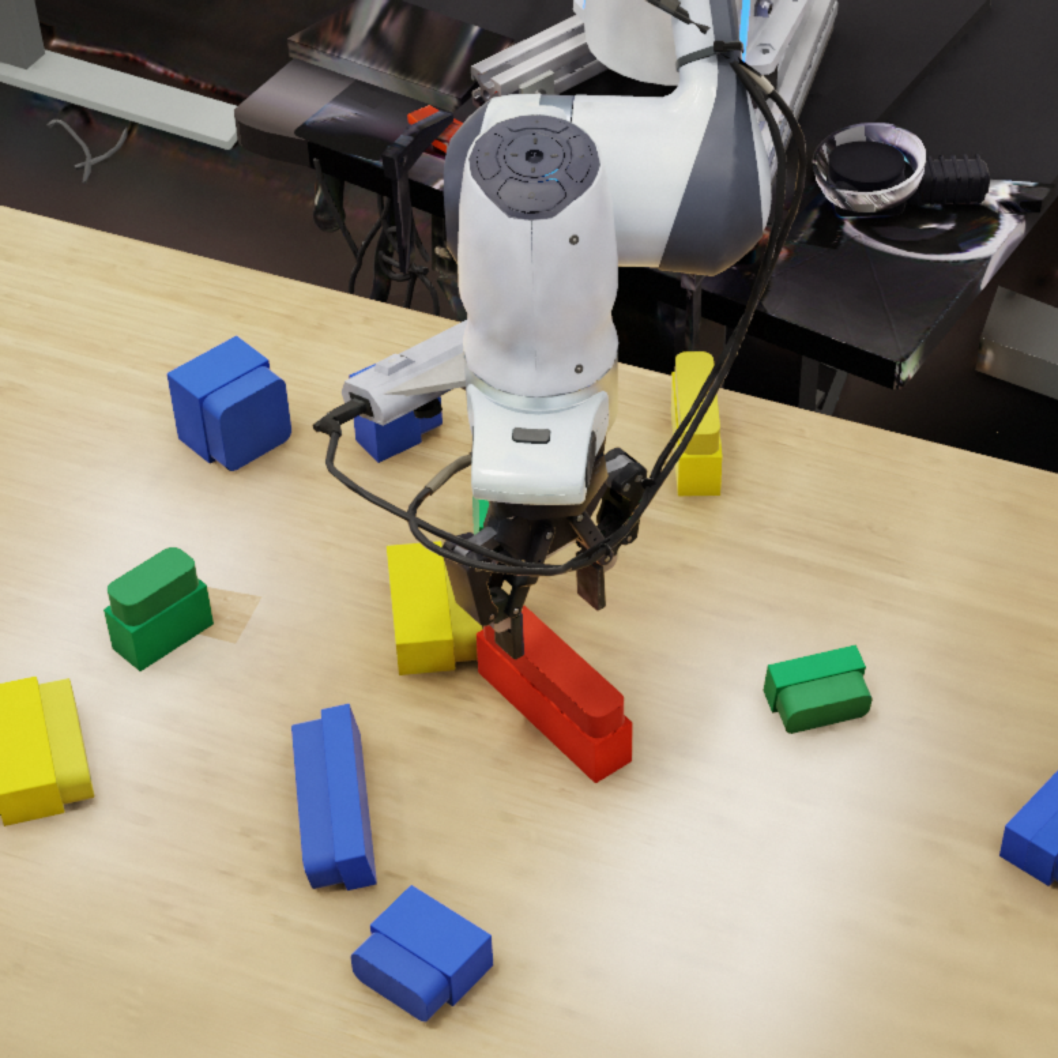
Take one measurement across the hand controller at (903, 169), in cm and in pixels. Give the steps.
Real span ~ 14.4 cm
Endpoints: (814, 169), (988, 169)
Apparent span = 988 - 814 = 174 px
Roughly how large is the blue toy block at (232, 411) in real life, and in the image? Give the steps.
Real span ~ 8.4 cm
Endpoints: (201, 354), (257, 457)
Apparent span = sqrt((257 - 201)**2 + (457 - 354)**2) = 117 px
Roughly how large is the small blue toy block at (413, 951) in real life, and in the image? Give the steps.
Real span ~ 7.1 cm
Endpoints: (370, 923), (470, 987)
Apparent span = sqrt((470 - 370)**2 + (987 - 923)**2) = 119 px
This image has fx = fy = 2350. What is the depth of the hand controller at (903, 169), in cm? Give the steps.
Distance from the camera = focal length * real span / apparent span = 2350 * 14.4 / 174 = 194.5 cm
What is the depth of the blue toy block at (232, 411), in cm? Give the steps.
Distance from the camera = focal length * real span / apparent span = 2350 * 8.4 / 117 = 168.7 cm
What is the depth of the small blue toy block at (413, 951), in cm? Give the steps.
Distance from the camera = focal length * real span / apparent span = 2350 * 7.1 / 119 = 140.2 cm
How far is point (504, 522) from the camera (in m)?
1.401
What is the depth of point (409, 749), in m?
1.542
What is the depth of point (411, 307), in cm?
308.8
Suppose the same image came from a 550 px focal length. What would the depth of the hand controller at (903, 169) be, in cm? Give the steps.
Distance from the camera = focal length * real span / apparent span = 550 * 14.4 / 174 = 45.5 cm
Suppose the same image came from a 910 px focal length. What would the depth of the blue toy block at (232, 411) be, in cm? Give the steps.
Distance from the camera = focal length * real span / apparent span = 910 * 8.4 / 117 = 65.3 cm
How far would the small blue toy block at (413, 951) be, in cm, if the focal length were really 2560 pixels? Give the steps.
Distance from the camera = focal length * real span / apparent span = 2560 * 7.1 / 119 = 152.7 cm
